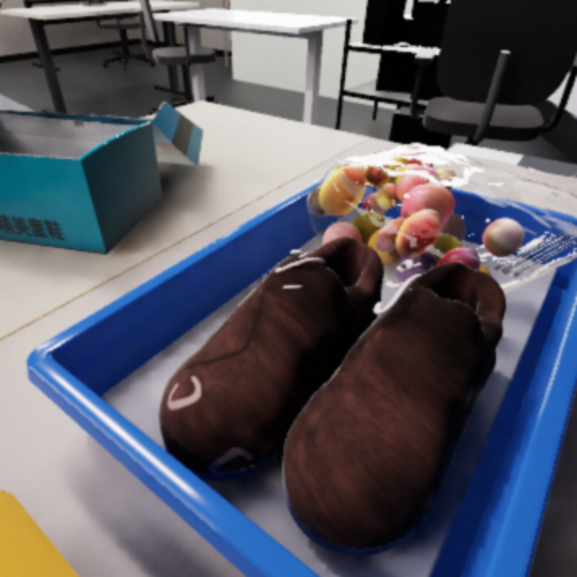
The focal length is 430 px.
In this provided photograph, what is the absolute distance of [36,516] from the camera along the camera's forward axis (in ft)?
0.705

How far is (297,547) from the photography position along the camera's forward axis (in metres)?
0.189

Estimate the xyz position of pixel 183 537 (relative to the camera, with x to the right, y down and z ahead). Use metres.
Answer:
(-0.055, 0.128, 0.212)

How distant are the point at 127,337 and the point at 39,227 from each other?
8.83 inches

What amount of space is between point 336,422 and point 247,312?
76 mm

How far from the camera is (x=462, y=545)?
0.708ft

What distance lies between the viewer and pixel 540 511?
0.170m

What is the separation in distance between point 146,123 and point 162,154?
0.385ft

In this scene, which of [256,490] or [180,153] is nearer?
[256,490]

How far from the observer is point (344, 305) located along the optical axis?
0.777 feet

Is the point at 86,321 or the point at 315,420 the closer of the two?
the point at 315,420

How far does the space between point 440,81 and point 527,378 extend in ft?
5.832

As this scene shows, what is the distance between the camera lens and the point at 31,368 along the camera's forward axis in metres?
0.215

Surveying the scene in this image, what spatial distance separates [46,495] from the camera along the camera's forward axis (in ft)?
0.735

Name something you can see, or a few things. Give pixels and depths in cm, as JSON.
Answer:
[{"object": "brown shoe", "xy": [401, 380], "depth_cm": 20.0}]

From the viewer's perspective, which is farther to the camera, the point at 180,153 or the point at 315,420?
the point at 180,153

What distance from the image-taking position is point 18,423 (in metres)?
0.259

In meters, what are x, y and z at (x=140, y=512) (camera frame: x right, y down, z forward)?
(-0.081, 0.121, 0.220)
